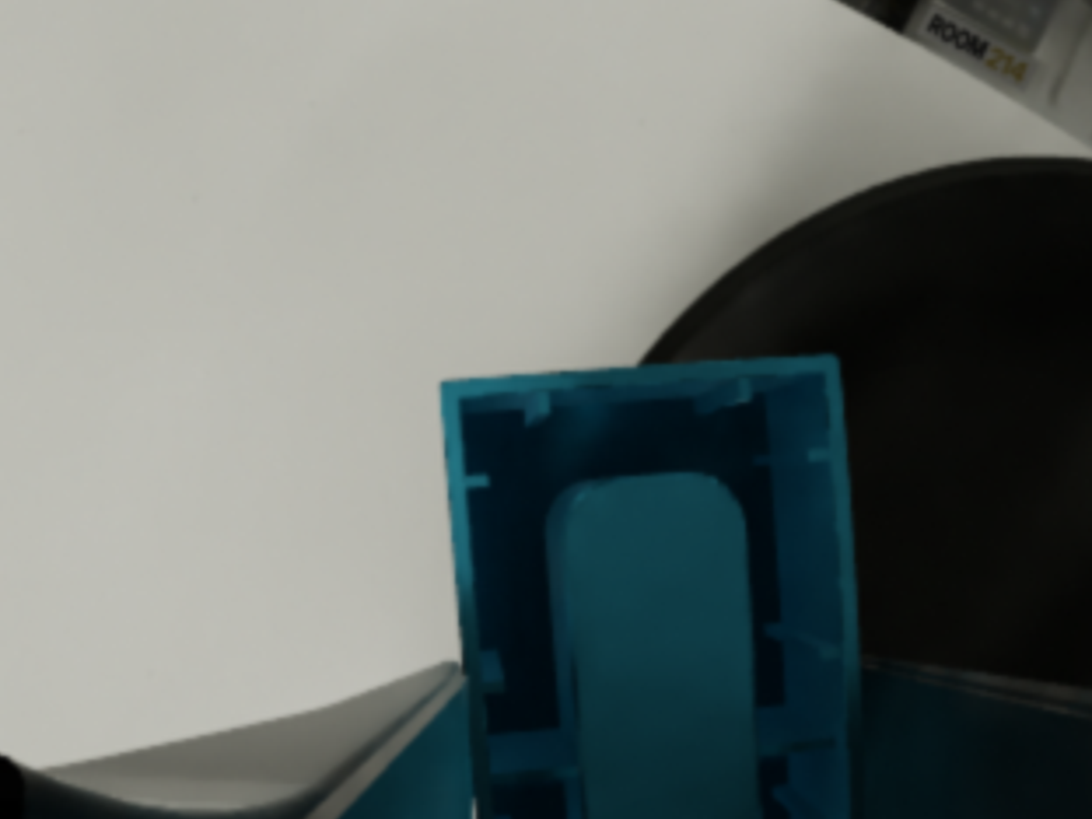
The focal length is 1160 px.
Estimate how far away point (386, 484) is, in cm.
21.2
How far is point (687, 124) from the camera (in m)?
0.216
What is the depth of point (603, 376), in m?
0.088
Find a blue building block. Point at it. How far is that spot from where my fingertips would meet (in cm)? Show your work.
Where the fingertips would meet: at (641, 702), depth: about 10.2 cm
Blue building block: at (582, 523), depth: about 8.9 cm
Ahead = object depth - fingertip depth = 8.9 - 10.2 = -1.3 cm
Right of the fingertips: about -0.6 cm
Down from the fingertips: about -1.6 cm
Total distance = sqrt(ahead^2 + right^2 + down^2) = sqrt((-1.3)^2 + (-0.6)^2 + (-1.6)^2) = 2.1 cm
